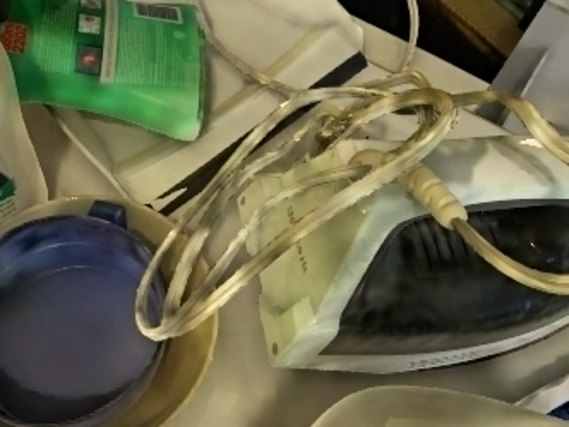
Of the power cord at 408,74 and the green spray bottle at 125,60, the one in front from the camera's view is the power cord.
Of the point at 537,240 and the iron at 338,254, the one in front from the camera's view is the iron at 338,254.
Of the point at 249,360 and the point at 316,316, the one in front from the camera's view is the point at 316,316.
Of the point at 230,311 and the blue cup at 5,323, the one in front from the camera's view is the blue cup at 5,323.
